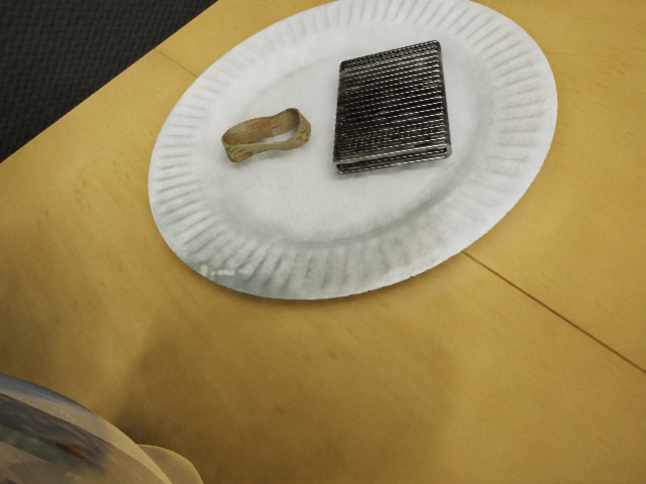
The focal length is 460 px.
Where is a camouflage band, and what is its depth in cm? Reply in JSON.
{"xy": [232, 135], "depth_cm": 27.1}
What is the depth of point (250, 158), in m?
0.277
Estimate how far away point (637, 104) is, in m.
0.221
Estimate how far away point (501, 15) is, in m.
0.262
